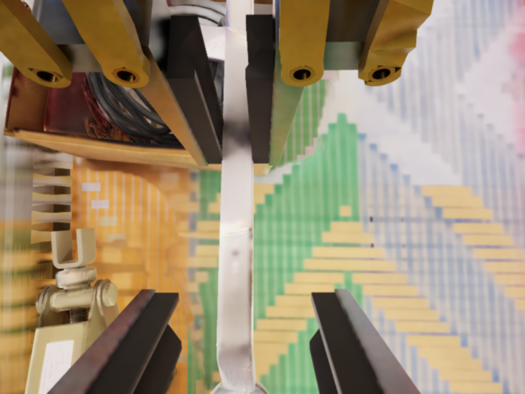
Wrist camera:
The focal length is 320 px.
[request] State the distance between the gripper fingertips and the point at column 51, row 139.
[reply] Something like 18.4 cm.
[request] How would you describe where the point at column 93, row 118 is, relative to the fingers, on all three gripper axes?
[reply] 11.8 cm left, 7.0 cm up and 14.5 cm forward, gripper frame.
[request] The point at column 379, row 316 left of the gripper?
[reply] no
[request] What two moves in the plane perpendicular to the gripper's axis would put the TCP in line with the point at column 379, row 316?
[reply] Aligning the claw with the point at column 379, row 316 in the tool frame takes 11.2 cm right and 10.4 cm down.
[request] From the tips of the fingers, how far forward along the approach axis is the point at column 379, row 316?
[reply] Roughly 16.8 cm ahead of the tips.
